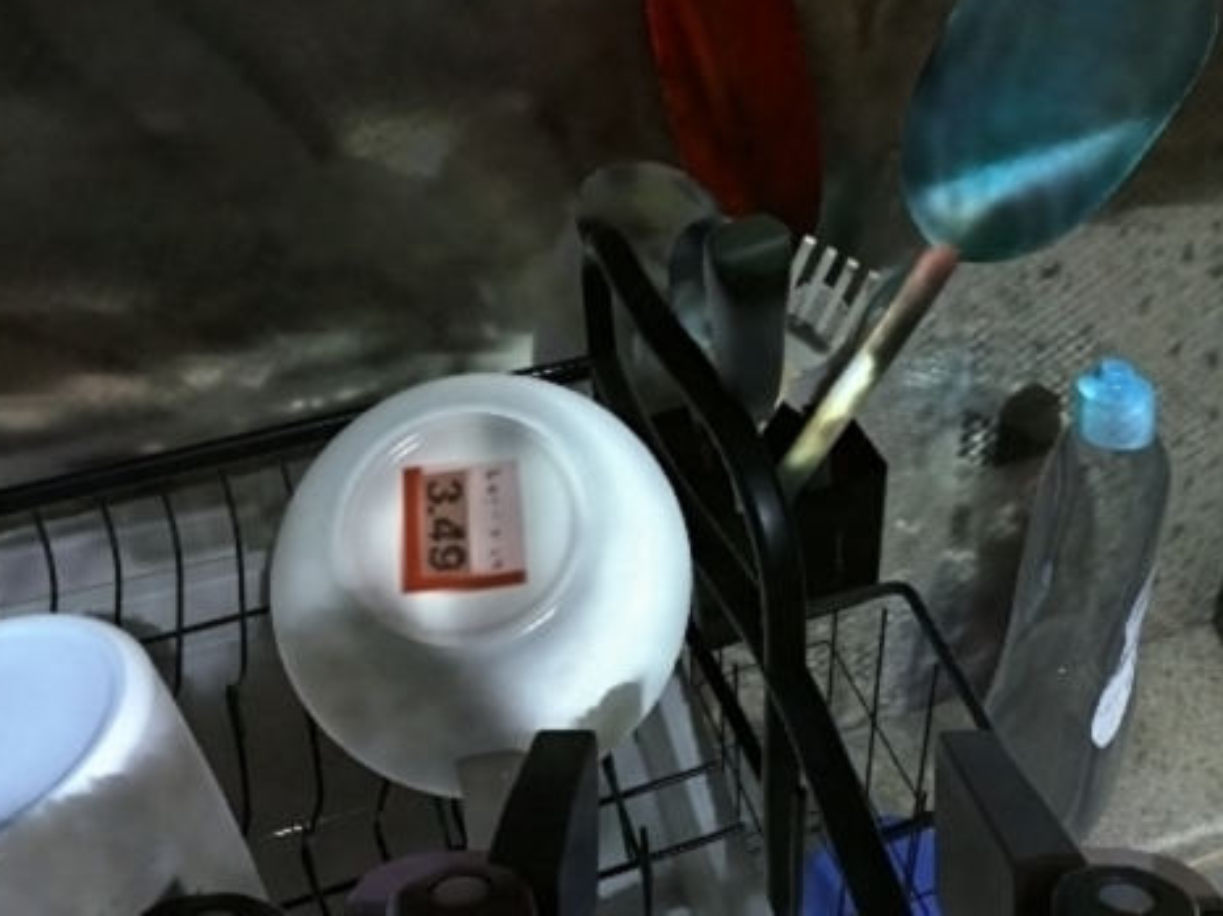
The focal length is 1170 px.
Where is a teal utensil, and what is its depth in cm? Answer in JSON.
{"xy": [993, 153], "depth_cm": 33.2}
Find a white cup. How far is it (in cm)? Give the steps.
Location: (460, 515)
Edge pixels: (331, 737), (634, 433)
Span in the image = √((634 − 331)² + (737 − 433)²) = 429 px
Actual span ≈ 10.0 cm
Distance from the camera = focal length × actual span / span in the image = 1170 × 10.0 / 429 = 27.3 cm
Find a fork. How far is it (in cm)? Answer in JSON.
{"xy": [804, 347], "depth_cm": 36.1}
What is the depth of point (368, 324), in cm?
44.5
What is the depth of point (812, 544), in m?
0.437
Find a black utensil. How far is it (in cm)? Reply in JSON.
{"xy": [754, 276], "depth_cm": 22.4}
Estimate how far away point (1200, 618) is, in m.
0.736
